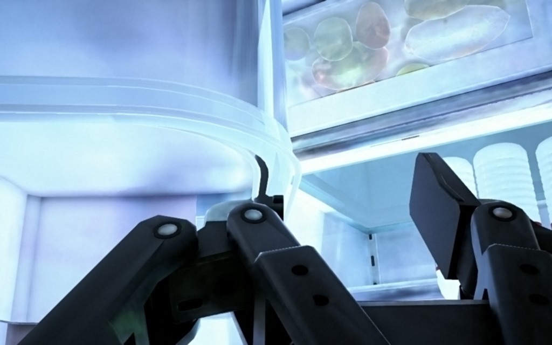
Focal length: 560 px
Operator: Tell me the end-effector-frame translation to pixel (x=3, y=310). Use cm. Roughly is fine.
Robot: Left by 20 cm, then down by 17 cm, then forward by 16 cm.
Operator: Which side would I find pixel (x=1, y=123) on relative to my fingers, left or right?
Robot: Left.
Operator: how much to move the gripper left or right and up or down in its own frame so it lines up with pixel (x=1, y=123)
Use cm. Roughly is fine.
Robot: Left by 17 cm, then down by 3 cm.
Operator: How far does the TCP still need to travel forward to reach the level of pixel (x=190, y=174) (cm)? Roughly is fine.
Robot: 21 cm.
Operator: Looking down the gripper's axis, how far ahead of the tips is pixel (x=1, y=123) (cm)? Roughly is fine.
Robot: 14 cm.
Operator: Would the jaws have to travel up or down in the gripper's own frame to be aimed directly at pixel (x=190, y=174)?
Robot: Down.
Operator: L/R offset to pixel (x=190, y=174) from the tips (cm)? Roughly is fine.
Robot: Left by 7 cm.
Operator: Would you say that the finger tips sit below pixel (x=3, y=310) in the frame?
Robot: No.
